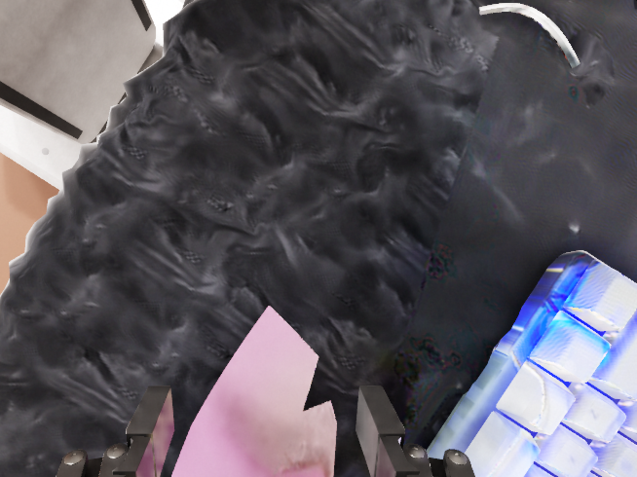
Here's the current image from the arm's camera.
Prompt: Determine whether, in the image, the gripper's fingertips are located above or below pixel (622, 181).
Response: below

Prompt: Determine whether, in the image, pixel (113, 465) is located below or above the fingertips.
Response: below

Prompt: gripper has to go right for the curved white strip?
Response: yes

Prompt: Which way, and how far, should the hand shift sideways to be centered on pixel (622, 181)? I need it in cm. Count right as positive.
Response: 15.6

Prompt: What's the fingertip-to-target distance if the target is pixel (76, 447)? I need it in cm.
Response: 8.9

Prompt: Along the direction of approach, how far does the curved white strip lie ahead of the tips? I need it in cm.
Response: 7.1

